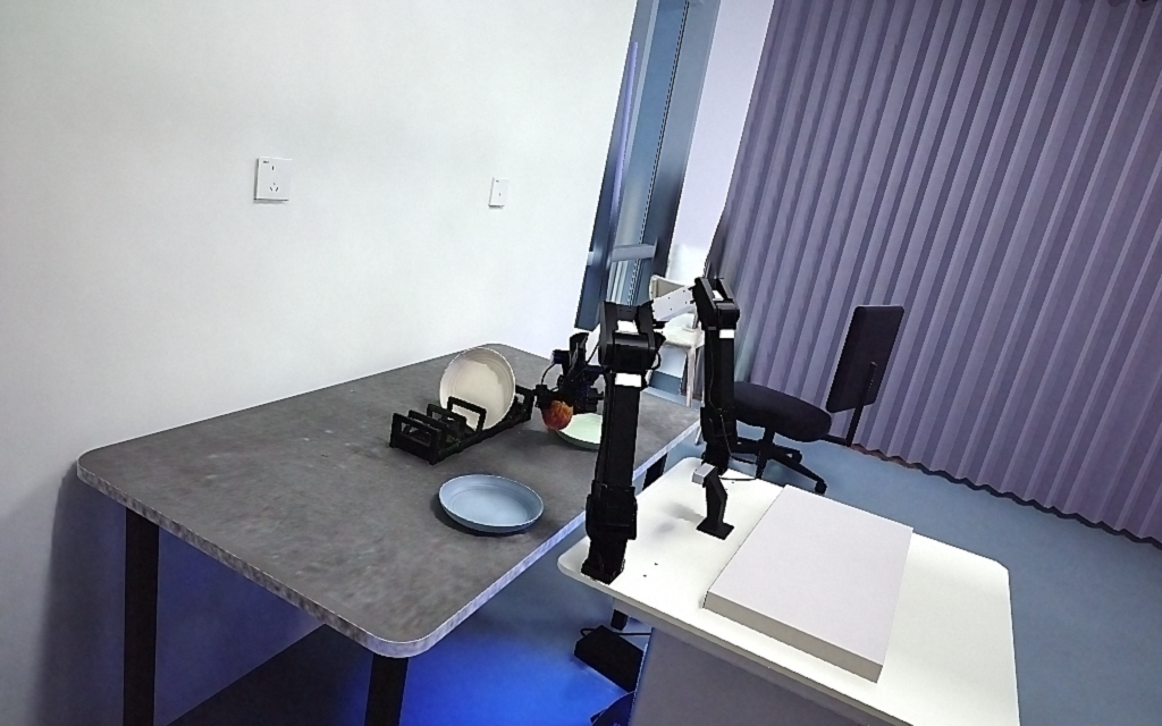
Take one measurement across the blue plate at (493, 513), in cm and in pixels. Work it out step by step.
Actual size: about 18.8 cm
Opposite edges: (441, 504), (542, 504)
Size in pixels = 542 - 441 = 101 px
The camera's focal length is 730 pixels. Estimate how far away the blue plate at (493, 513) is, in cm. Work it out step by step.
Distance from the camera = focal length * actual size / size in pixels = 730 * 18.8 / 101 = 135.9 cm
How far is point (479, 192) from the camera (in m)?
2.148
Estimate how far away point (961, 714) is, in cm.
103.5
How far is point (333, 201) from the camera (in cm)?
165.3
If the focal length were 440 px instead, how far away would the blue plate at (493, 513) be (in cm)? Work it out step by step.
Distance from the camera = focal length * actual size / size in pixels = 440 * 18.8 / 101 = 81.9 cm
